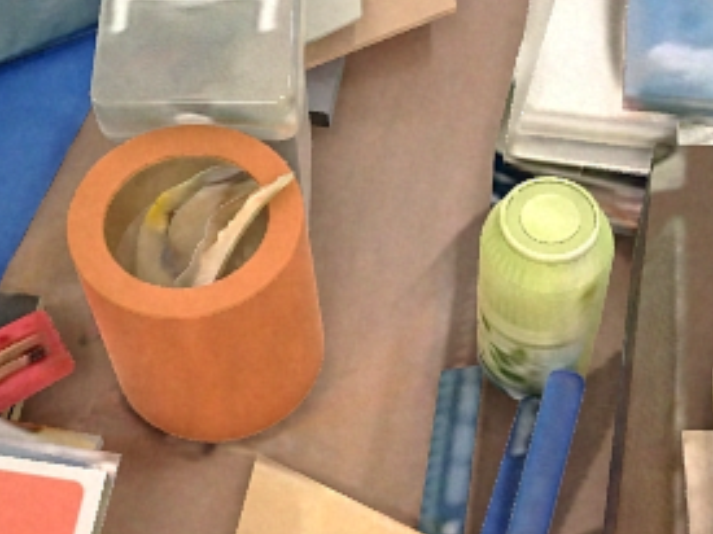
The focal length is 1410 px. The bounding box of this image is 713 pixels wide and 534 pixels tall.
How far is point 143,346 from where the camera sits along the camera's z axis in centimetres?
81.5

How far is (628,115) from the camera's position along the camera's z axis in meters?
0.923

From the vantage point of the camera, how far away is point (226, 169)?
0.872 m

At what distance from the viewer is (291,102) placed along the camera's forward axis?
2.761ft

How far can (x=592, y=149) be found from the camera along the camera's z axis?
0.932m

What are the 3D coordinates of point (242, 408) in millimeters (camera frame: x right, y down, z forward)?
(-70, 88, 875)

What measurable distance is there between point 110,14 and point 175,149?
0.330ft

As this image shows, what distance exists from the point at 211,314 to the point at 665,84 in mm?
339

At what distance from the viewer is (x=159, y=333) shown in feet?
2.610

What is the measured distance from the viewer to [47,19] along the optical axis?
43.41 inches

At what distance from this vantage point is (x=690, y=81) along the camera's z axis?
0.906 m

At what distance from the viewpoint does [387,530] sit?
2.795 ft

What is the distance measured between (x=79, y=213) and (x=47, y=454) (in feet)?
0.463

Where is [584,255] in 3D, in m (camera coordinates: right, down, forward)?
(0.129, -0.007, 0.792)

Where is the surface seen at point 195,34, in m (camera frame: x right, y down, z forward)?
(-0.096, -0.140, 0.867)
